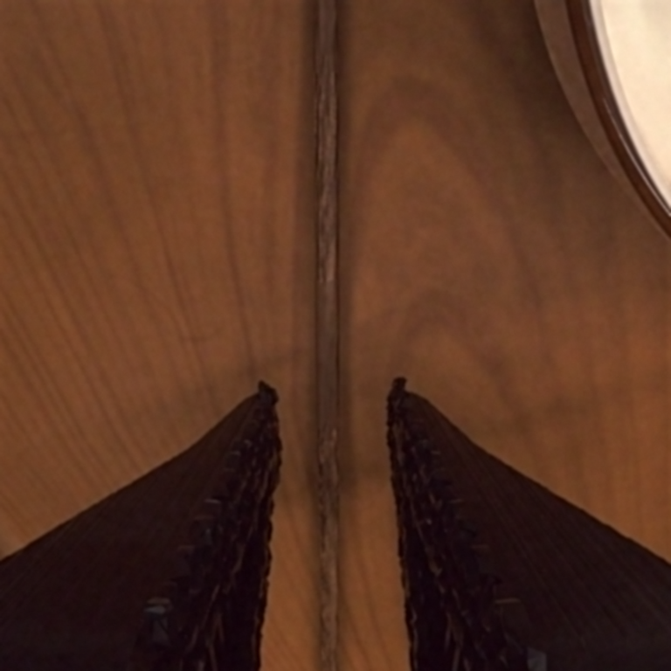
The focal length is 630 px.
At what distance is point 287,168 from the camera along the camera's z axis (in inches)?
5.00

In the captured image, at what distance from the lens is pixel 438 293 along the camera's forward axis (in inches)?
5.53

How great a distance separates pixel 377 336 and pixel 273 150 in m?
0.05

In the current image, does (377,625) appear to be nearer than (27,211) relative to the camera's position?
No

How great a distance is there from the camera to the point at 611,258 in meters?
0.14

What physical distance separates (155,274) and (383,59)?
6.5 centimetres

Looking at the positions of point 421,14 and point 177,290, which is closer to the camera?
point 421,14

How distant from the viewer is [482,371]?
15.1 cm

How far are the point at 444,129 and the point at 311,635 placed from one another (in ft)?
0.52

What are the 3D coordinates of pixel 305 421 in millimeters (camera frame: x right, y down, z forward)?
(-8, 22, 159)

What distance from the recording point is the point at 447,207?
0.428 feet

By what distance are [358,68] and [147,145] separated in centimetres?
4.4

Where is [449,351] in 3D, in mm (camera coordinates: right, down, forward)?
(27, 4, 148)

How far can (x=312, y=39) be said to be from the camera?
11.5 centimetres

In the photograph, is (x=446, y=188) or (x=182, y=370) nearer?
(x=446, y=188)

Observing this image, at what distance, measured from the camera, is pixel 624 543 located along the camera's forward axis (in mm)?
61

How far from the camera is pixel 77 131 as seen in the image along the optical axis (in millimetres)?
124
